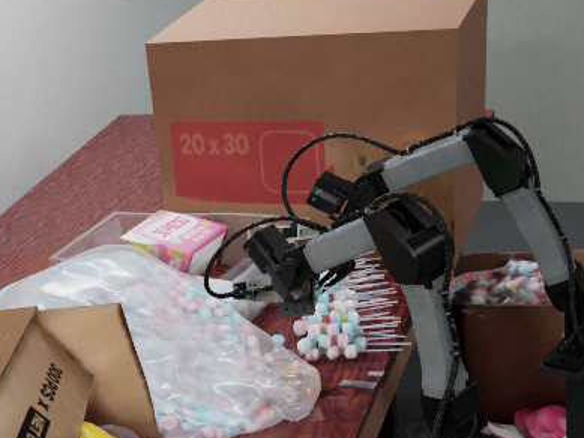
From the viewpoint of this photo, point (164, 99) is 2.8 meters away.
From the viewpoint of this photo, point (398, 30) is 2.6 meters away.
From the viewpoint of this photo, point (167, 75) is 2.8 meters away.
From the viewpoint of this photo, point (307, 27) is 2.7 meters away.
